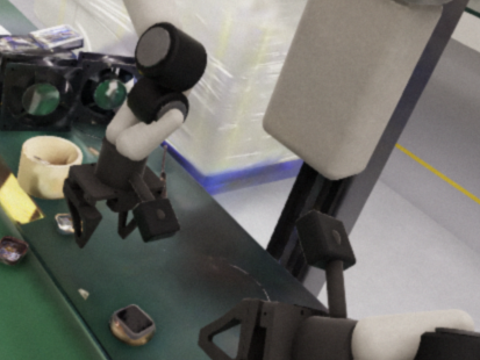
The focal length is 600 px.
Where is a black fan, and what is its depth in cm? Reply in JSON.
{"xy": [27, 91], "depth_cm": 98.5}
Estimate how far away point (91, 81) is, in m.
1.099
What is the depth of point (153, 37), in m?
0.649
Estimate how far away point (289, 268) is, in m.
1.138
